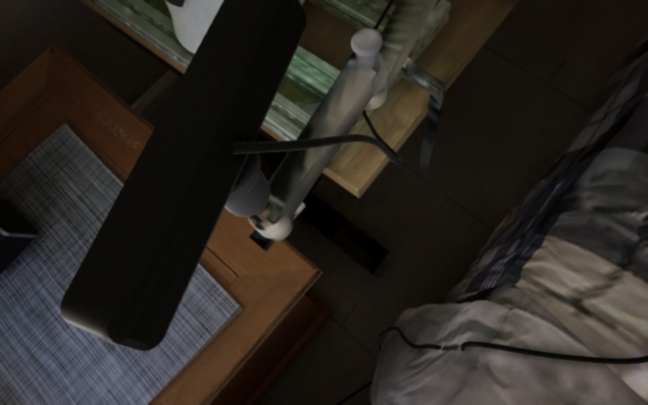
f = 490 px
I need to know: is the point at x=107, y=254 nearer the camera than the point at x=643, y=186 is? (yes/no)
Yes
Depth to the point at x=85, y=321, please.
17.7 cm
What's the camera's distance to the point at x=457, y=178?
135.5 cm
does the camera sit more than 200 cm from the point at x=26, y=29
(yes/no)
No
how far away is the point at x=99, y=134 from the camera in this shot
80.7 cm
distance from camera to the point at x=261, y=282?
69.7 cm
